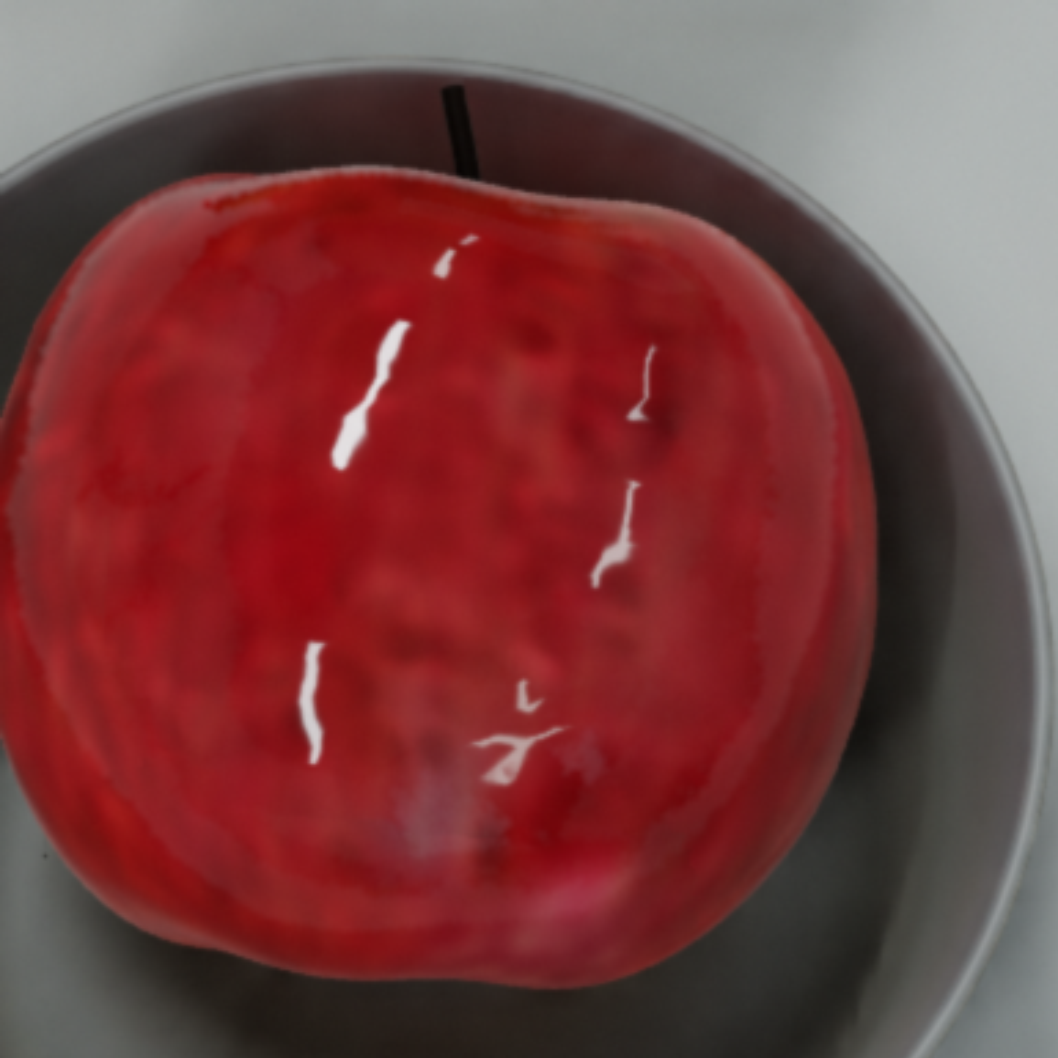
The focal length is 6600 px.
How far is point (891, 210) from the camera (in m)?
0.652
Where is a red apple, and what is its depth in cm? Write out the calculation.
Location: (322, 460)
Edge pixels: (438, 173), (438, 978)
Span in the image = 978 - 173 = 805 px
True span: about 6.9 cm
Distance from the camera = focal length * true span / span in the image = 6600 * 6.9 / 805 = 56.6 cm
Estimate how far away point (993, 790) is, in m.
0.595
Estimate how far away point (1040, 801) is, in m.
0.582
